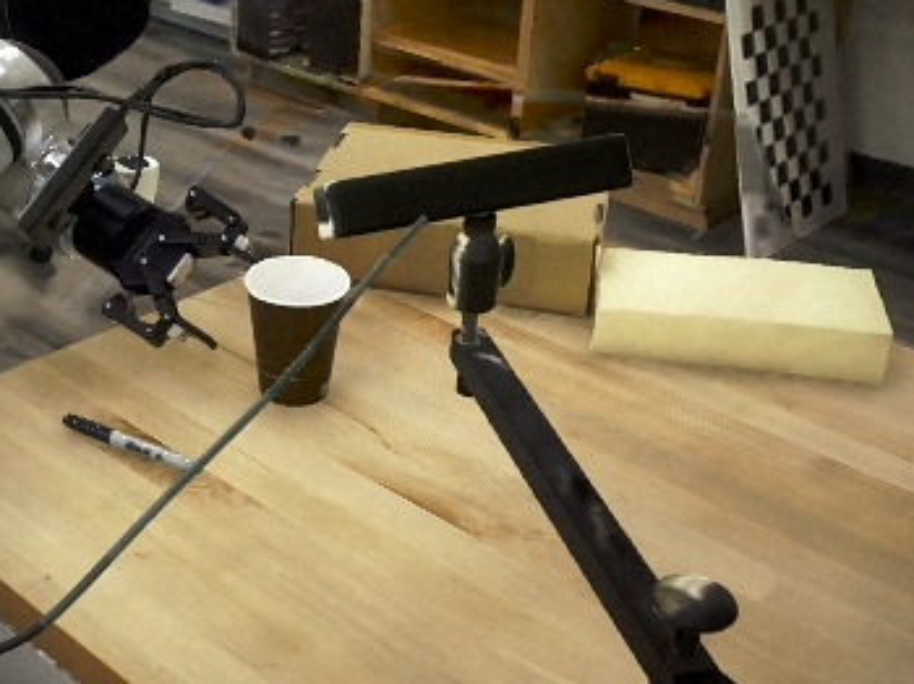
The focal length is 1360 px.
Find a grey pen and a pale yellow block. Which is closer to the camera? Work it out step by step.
Grey pen: pixel (134, 447), depth ≈ 108.7 cm
Pale yellow block: pixel (826, 330), depth ≈ 120.4 cm
Depths: 108.7 < 120.4
Closer to the camera: grey pen
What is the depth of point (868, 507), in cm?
104.7
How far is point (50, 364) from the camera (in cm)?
122.1
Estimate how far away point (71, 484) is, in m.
1.05
